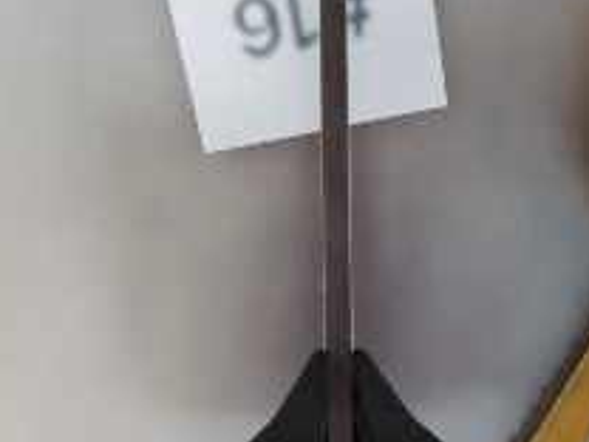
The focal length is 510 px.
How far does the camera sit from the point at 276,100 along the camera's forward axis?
0.397 feet

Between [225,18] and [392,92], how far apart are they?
0.040 metres

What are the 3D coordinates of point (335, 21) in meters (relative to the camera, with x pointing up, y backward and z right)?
(0.038, -0.106, 0.009)

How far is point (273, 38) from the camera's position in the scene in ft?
0.394

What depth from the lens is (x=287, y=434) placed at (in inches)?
2.83

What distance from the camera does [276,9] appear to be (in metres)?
0.119

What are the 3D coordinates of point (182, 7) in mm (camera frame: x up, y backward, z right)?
(45, -121, -24)

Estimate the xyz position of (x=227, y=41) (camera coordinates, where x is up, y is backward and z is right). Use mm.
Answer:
(39, -121, -14)

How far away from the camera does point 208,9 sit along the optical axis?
0.395 feet

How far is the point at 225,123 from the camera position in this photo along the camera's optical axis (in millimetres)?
122

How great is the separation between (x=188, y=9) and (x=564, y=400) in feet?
0.418

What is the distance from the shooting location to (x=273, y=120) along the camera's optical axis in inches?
4.79

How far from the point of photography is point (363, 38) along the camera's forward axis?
118mm

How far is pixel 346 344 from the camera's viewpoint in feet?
0.367
